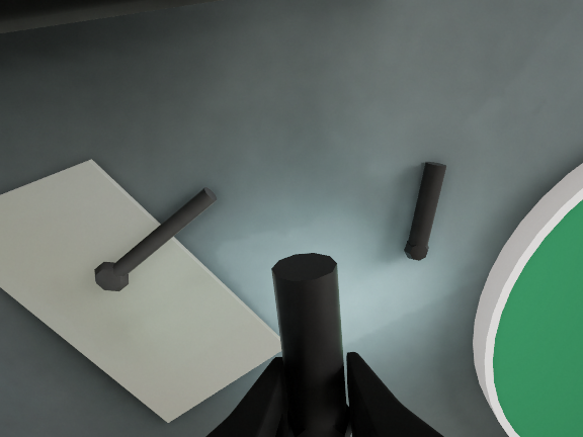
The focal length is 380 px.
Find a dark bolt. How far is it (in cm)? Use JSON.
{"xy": [420, 217], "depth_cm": 28.3}
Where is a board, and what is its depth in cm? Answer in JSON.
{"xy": [178, 299], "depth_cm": 31.2}
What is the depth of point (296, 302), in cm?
8.6
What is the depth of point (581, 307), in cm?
30.8
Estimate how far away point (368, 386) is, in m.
0.083
